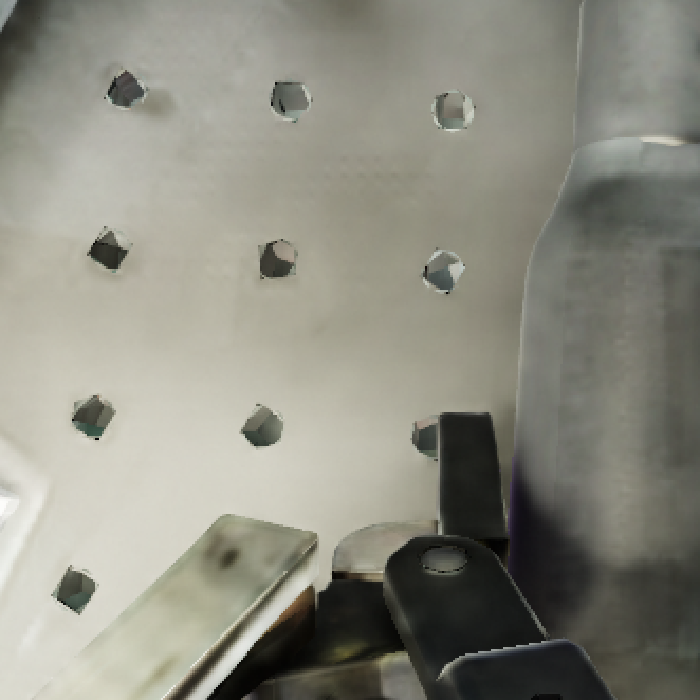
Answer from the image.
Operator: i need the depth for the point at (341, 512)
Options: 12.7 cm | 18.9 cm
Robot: 18.9 cm
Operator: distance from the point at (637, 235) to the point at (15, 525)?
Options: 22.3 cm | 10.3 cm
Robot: 10.3 cm
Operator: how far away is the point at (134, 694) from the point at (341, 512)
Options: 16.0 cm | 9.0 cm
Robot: 9.0 cm
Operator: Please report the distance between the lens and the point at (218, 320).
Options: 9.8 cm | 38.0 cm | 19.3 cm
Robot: 19.3 cm
